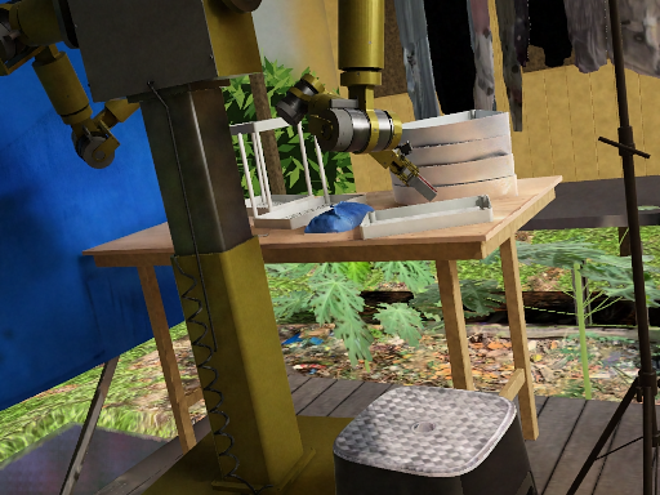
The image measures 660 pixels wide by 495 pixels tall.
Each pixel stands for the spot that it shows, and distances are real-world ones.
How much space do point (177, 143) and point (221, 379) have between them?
48.9 centimetres

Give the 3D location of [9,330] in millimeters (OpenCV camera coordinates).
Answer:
(-857, 222, 1838)

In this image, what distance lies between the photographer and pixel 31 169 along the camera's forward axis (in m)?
1.904

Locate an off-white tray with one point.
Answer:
(498, 125)

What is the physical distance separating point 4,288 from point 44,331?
0.556 ft

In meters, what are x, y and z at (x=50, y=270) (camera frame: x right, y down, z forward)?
(-0.787, 0.064, 1.937)

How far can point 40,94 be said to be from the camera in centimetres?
192.9

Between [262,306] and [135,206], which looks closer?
[262,306]

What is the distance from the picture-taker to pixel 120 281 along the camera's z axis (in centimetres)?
213.8

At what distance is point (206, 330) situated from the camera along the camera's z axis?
1.352 m

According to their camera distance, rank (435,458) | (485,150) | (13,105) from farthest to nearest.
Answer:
1. (13,105)
2. (485,150)
3. (435,458)

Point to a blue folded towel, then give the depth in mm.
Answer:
(334, 223), 1601 mm

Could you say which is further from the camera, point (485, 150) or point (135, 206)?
point (135, 206)

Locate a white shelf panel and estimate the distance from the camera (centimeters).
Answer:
[442,223], 143.8 centimeters

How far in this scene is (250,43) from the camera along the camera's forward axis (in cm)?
132.3

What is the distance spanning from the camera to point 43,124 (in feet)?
6.355

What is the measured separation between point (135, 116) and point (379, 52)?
1247 mm

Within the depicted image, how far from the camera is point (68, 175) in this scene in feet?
6.570

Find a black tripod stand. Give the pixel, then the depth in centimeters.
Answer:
[649, 379], 132.0 centimeters

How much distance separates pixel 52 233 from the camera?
1.943m

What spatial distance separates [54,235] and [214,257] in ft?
2.707
